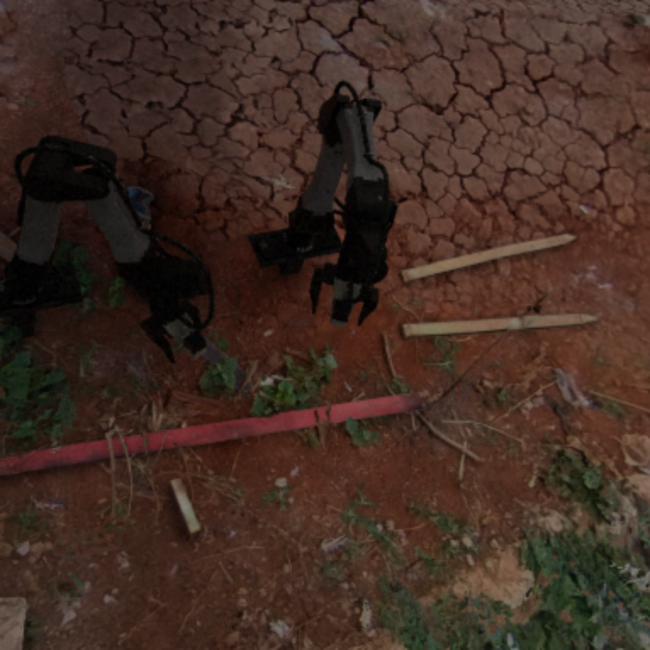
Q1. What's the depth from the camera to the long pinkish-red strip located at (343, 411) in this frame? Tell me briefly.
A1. That's 1.90 m.

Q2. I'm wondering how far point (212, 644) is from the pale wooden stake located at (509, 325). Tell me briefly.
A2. I'd say 1.08 m.

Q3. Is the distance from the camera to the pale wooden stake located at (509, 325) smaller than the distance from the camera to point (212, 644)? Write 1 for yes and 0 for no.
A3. 0

